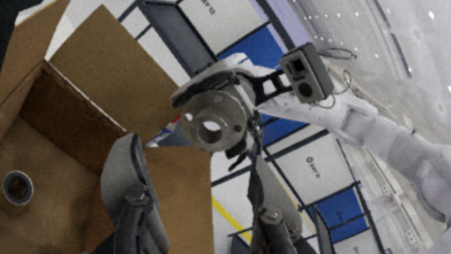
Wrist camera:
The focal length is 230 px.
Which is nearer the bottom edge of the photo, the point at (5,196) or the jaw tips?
The point at (5,196).
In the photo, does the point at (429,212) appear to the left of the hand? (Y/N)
N.
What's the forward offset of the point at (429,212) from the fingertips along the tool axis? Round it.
Around 6 centimeters.
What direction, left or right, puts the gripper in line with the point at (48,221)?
Left.
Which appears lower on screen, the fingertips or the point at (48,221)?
The point at (48,221).
